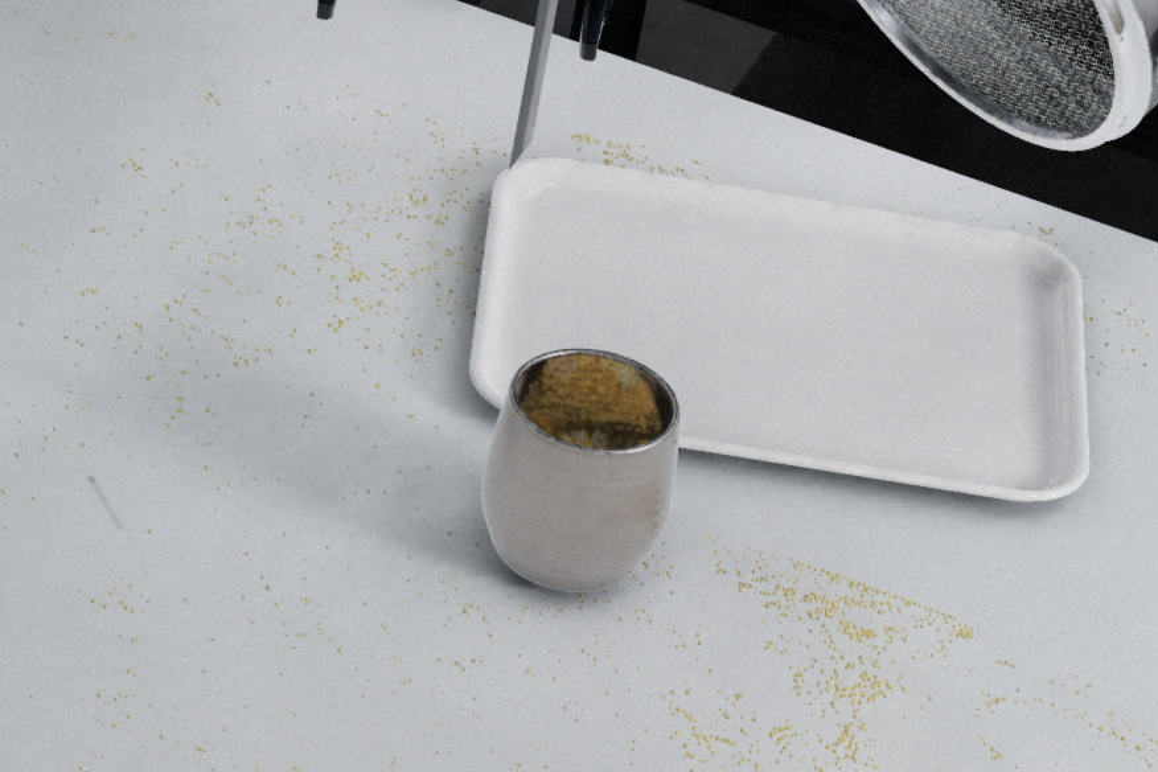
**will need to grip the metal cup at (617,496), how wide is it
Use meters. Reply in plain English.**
Side to side, the width of the metal cup at (617,496) is about 0.07 m.

